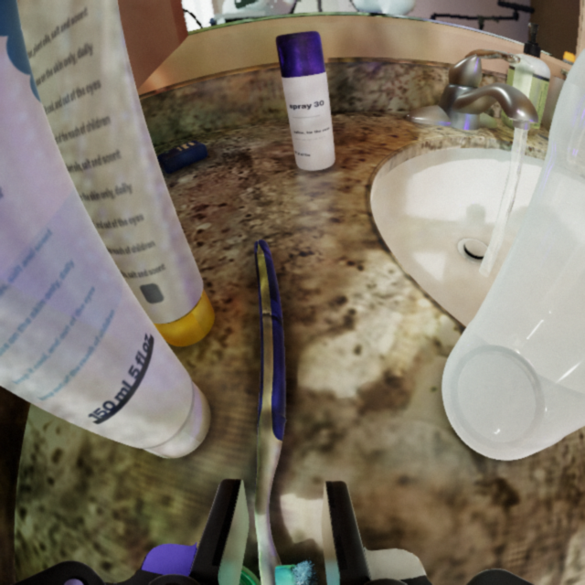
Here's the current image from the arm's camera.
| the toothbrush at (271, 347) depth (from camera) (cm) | 12 |
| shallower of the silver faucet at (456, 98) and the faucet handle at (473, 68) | faucet handle |
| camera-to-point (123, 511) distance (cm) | 9 |
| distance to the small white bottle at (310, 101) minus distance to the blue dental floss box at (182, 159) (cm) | -8 |
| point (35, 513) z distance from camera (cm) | 8 |
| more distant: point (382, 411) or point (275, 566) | point (382, 411) |
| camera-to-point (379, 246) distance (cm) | 17 |
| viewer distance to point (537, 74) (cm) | 24 |
